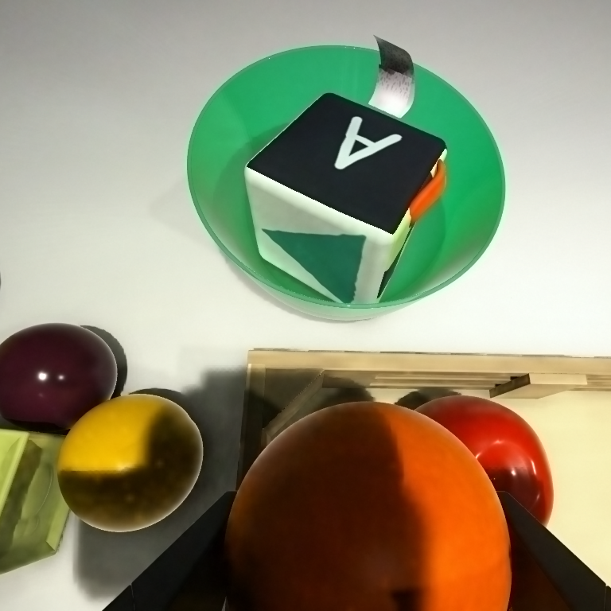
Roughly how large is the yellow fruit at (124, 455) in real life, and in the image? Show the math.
Actual size ≈ 5.7 cm
Edges: (89, 410), (169, 514)
Size in the image = √((169 − 89)² + (514 − 410)²) = 131 px
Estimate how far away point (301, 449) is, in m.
0.10
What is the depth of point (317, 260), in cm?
22.0
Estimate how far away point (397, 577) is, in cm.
7.9
